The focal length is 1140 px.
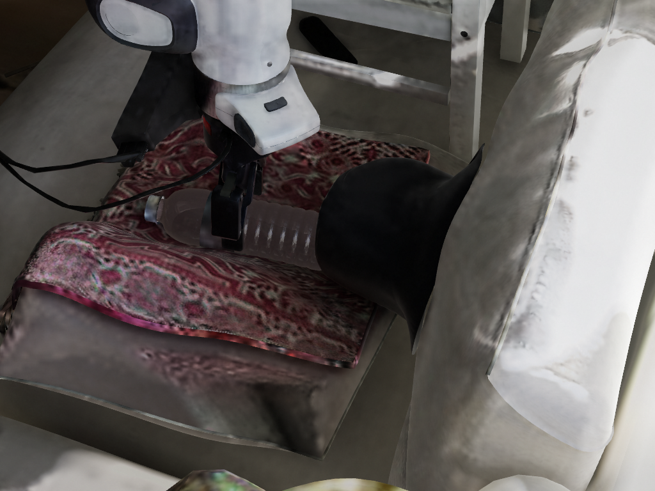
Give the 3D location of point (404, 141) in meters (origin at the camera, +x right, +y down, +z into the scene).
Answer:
(0.091, -0.122, 1.344)

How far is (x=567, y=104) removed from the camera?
98.7 cm

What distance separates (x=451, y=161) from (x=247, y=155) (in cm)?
34.7

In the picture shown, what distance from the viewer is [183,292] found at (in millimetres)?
1061

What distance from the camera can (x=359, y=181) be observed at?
43.56 inches

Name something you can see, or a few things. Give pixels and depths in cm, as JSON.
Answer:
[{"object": "black hat", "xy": [416, 202], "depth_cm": 107.2}, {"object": "black remote control", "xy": [321, 41], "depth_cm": 157.2}]

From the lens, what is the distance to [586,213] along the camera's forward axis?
2.832ft

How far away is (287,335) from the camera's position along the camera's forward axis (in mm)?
1055

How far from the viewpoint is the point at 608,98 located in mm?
971

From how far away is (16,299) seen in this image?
108.1 centimetres

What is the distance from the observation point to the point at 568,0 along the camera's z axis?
1185mm

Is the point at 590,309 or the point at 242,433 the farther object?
the point at 242,433

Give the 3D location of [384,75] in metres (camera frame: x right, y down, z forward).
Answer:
(0.067, -0.201, 1.351)

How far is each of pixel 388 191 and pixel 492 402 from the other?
397 millimetres

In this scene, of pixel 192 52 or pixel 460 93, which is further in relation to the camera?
pixel 460 93

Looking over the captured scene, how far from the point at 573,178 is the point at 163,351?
0.411m

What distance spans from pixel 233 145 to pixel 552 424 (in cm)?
45.2

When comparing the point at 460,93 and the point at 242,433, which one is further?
the point at 460,93
